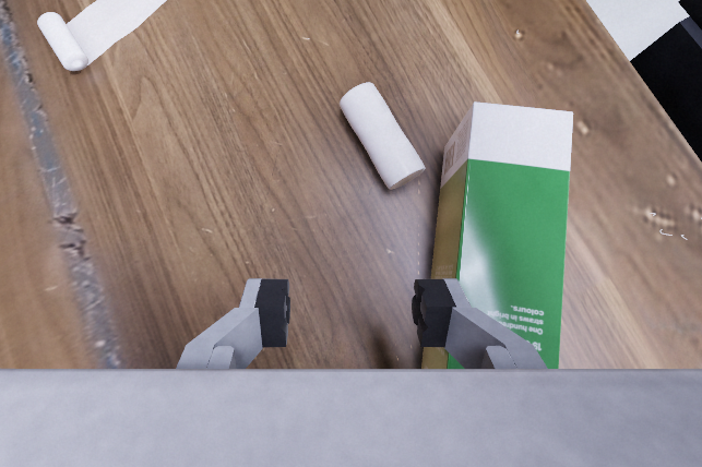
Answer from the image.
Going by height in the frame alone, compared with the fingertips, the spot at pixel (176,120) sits higher.
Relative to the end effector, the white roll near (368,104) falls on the right.
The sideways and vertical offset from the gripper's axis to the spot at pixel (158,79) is 15.7 centimeters left and 4.4 centimeters up.
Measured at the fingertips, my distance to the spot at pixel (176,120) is 24.9 centimeters.
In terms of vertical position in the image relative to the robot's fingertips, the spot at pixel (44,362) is further down.
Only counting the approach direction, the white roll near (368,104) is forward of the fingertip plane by 17.0 centimeters.
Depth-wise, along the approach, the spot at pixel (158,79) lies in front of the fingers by 23.2 centimeters.
